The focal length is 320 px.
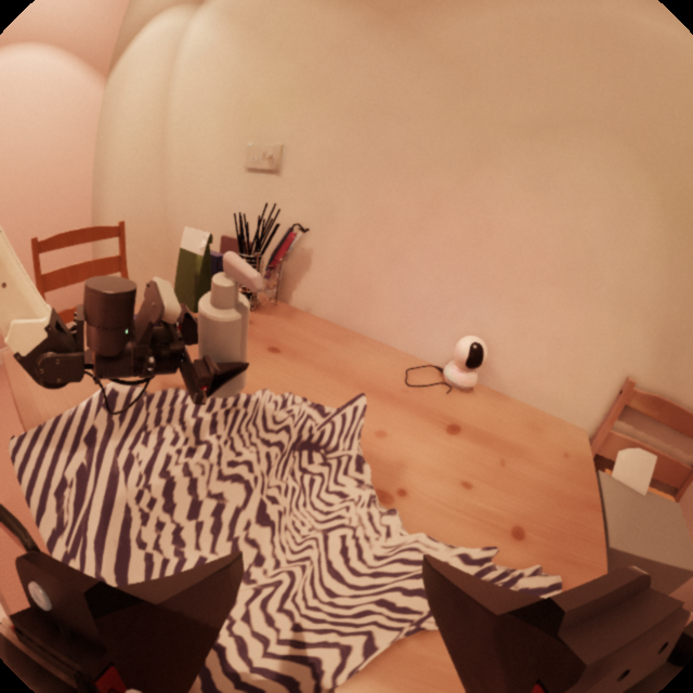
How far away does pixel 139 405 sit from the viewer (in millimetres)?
439

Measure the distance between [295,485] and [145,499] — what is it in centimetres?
19.1

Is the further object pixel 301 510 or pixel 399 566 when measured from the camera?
pixel 301 510

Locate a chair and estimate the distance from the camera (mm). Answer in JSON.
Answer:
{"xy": [65, 239], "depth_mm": 801}

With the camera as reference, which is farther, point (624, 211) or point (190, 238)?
point (190, 238)

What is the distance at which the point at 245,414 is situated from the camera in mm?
469

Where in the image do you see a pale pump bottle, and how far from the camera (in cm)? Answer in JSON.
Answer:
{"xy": [227, 336], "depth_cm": 36.5}

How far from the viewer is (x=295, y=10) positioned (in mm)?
585

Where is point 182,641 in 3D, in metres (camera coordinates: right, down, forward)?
(-0.046, 0.084, 0.055)

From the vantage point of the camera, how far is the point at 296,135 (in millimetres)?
752

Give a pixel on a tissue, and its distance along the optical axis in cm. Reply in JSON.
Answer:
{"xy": [628, 467], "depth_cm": 47.8}

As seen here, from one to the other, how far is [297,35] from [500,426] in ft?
3.867

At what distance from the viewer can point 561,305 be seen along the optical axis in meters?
0.592

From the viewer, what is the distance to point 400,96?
59.3 centimetres

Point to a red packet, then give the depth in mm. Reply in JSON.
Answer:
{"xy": [288, 240], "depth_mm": 850}

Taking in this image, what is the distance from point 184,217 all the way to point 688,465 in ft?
6.168

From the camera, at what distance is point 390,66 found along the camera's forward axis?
569mm

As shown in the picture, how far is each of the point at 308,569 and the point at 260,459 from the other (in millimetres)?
165

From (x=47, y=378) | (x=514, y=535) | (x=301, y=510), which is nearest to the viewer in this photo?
(x=47, y=378)

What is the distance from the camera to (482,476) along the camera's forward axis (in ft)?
1.531

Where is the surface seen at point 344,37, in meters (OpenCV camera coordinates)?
(-0.004, -0.826, 0.576)
